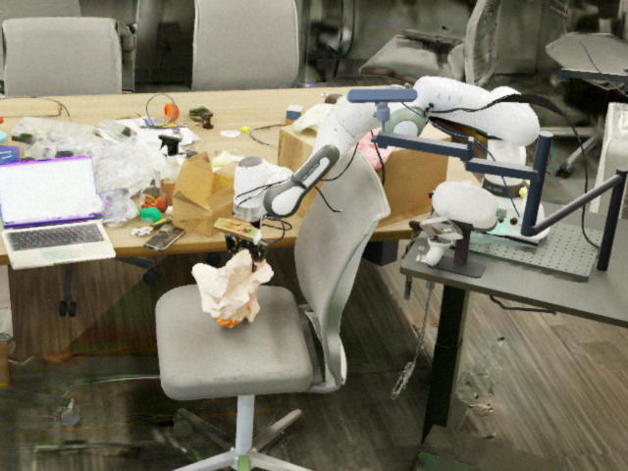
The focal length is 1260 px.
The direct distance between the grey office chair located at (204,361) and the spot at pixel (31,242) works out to 2.2 ft.
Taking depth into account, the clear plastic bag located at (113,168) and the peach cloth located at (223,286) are 2.4 ft apart.
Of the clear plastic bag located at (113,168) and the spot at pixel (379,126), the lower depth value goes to the spot at pixel (379,126).
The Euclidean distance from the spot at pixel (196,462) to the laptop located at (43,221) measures 2.9 ft.
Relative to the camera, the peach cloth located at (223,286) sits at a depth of 11.7 ft.
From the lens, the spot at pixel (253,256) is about 12.0 ft away.
